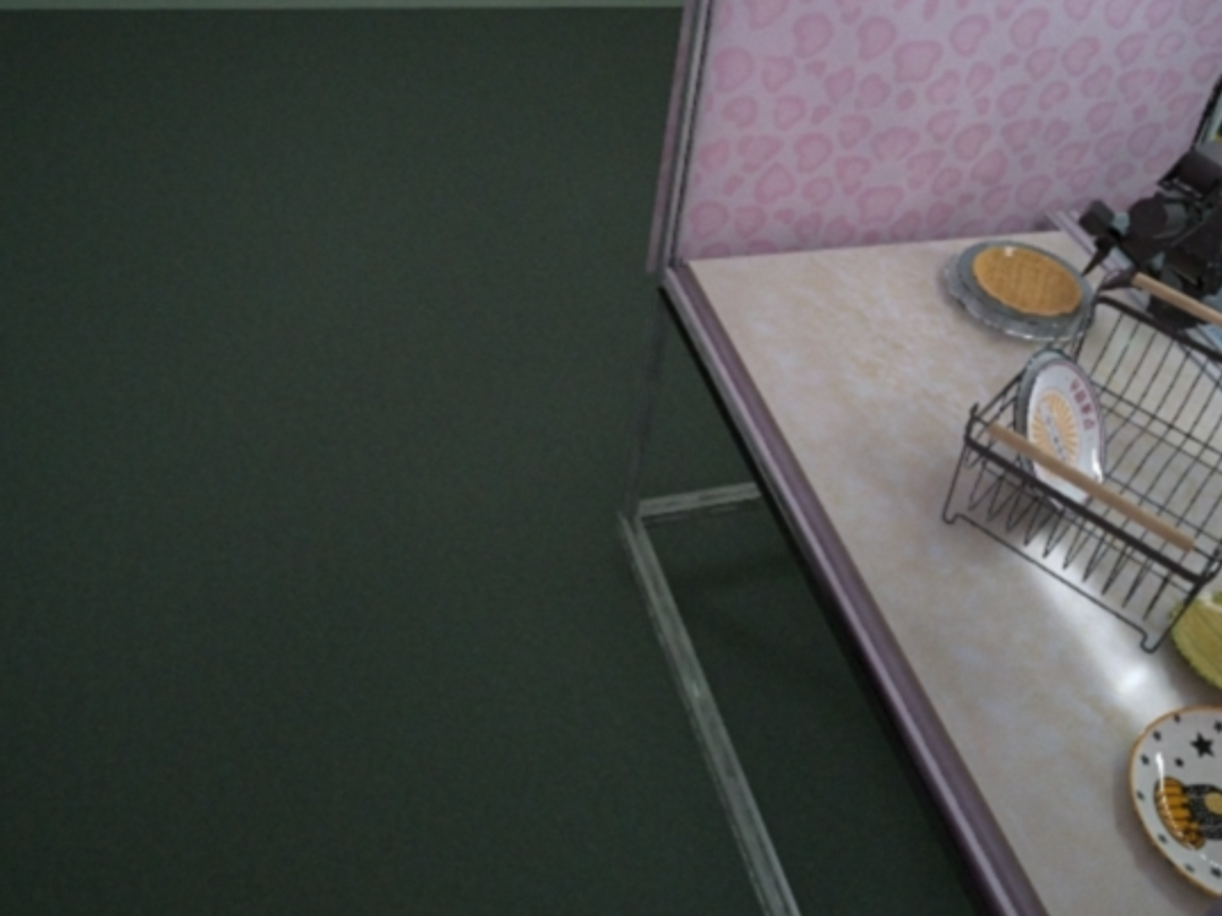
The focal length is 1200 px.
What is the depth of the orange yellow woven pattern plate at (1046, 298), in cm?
189.6
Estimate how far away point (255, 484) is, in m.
2.355
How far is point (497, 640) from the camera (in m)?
2.160
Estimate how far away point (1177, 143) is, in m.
2.189
